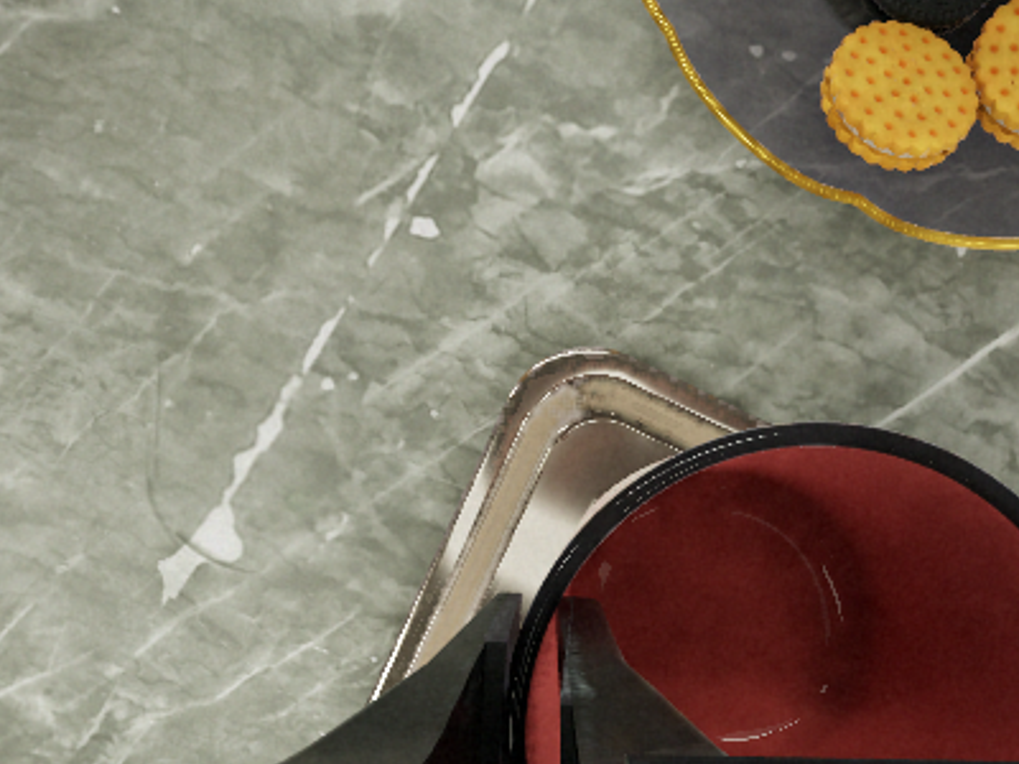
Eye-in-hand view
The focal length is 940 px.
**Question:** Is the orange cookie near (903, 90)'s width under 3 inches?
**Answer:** Yes.

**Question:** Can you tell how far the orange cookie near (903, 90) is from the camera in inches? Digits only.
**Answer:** 11.2

